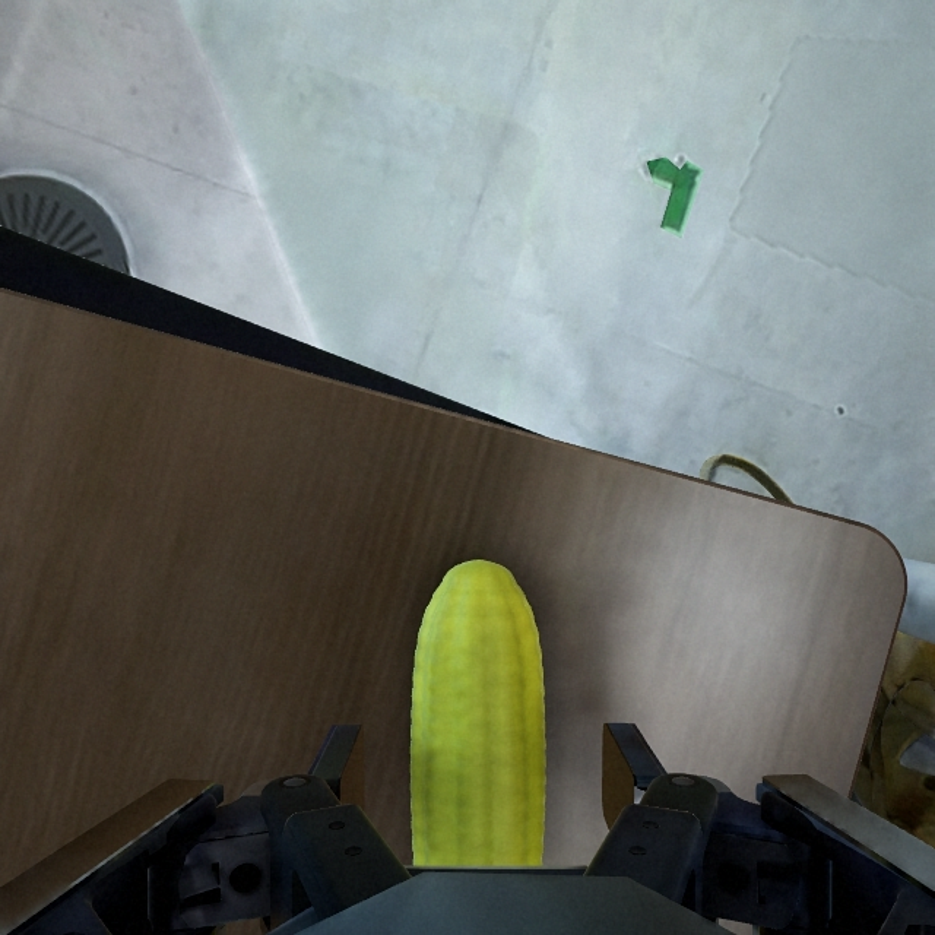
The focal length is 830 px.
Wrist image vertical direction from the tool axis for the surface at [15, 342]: up
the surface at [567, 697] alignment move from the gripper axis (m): right by 0.022 / up by 0.010
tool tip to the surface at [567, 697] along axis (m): 0.019
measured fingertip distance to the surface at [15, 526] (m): 0.136
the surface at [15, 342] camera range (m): 0.218
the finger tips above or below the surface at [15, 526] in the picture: below
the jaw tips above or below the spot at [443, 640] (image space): below
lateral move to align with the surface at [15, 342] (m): left by 0.122
